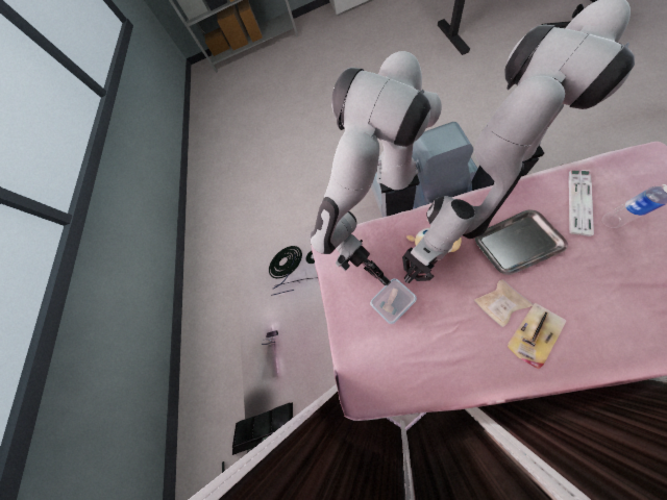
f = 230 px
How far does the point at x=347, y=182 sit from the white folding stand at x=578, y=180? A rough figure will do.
97 centimetres.
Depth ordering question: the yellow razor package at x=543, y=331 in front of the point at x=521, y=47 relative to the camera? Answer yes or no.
No.
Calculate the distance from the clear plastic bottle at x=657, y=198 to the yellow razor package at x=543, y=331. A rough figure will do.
49 centimetres.
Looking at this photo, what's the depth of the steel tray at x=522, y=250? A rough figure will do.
86 centimetres.
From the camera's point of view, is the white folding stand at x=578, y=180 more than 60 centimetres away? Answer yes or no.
Yes.
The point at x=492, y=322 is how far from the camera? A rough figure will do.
80 centimetres.
